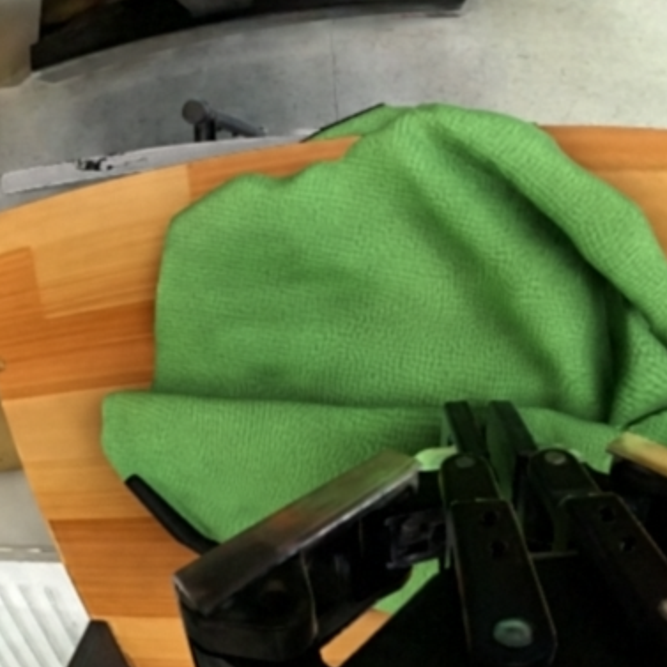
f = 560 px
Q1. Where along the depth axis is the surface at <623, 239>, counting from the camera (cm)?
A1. Approx. 15.7 cm

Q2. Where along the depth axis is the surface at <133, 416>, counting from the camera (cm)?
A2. Approx. 18.9 cm

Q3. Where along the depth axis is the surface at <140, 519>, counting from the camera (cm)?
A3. Approx. 22.4 cm

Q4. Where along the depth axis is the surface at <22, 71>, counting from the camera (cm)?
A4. Approx. 71.3 cm

